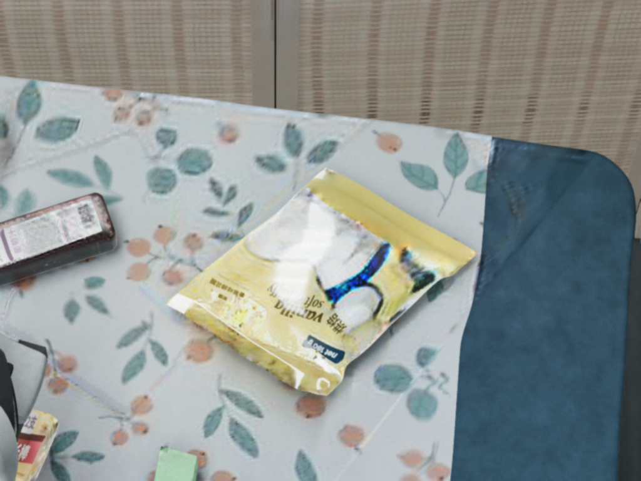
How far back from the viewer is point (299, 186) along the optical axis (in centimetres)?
239.1

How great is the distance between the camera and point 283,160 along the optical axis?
94.58 inches

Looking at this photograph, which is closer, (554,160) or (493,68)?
(554,160)

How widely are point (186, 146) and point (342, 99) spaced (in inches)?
18.72

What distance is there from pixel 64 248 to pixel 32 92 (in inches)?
8.01

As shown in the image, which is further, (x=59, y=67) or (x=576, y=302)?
(x=59, y=67)

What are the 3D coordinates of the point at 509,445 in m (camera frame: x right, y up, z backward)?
(0.184, -0.199, -2.287)

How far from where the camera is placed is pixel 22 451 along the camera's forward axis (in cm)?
220.5

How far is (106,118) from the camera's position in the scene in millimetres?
2417

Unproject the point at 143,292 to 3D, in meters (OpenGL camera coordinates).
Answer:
(-0.176, -0.051, -2.341)

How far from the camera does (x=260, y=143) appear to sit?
7.906 feet

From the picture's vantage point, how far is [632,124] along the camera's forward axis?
2.949 meters

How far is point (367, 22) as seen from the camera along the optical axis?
2673 mm

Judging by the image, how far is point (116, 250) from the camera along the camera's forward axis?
92.85 inches

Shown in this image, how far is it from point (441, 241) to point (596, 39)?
505mm

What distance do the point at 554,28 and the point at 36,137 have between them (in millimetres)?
652
